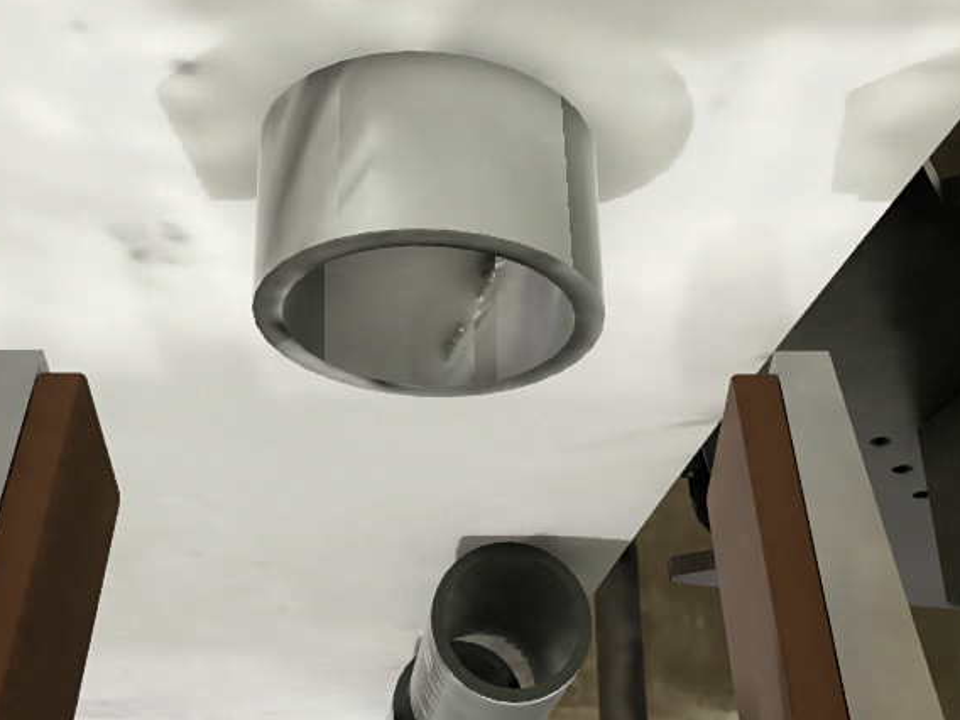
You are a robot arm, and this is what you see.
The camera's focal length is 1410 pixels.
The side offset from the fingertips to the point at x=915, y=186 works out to 13 centimeters to the right.
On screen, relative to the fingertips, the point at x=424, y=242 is higher.
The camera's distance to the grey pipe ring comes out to 12 centimeters.
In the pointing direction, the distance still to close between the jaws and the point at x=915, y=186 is 23 centimeters.
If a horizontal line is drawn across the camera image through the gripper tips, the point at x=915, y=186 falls above it.
